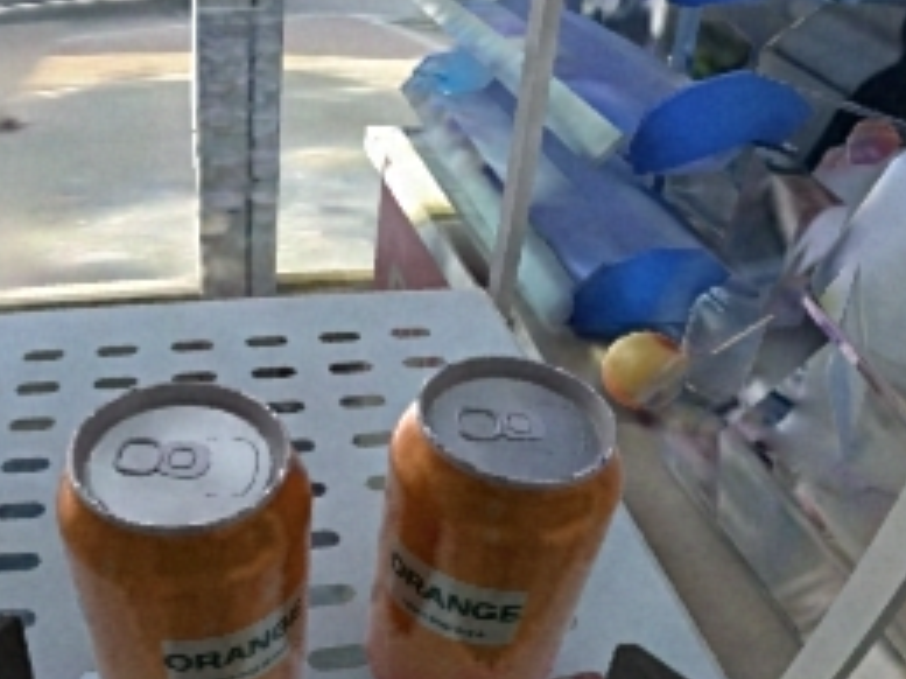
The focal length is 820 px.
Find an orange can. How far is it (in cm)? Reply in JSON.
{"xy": [487, 460], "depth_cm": 20.1}
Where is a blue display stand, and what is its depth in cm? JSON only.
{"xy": [575, 260], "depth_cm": 56.7}
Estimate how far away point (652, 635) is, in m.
0.285
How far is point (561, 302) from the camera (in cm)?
49.4
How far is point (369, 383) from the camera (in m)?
0.409
